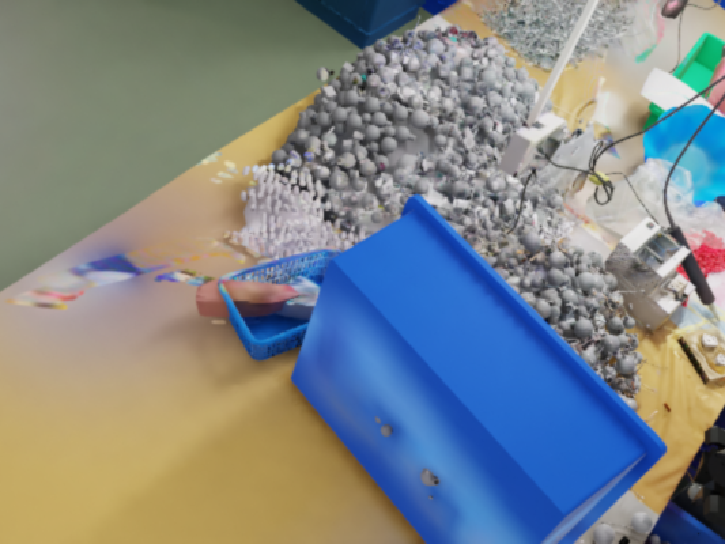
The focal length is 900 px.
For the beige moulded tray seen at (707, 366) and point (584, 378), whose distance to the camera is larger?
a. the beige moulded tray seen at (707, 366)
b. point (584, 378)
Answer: a
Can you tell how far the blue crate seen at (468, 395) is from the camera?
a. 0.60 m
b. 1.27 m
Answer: b
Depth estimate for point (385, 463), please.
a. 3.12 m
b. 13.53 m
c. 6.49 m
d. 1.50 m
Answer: d
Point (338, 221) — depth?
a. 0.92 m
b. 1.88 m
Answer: b
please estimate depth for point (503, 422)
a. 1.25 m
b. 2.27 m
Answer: a
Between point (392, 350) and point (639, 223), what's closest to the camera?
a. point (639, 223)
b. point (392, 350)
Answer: b
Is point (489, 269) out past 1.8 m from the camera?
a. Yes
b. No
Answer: b
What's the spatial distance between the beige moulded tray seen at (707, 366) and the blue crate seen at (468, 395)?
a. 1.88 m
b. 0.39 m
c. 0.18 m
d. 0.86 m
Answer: d
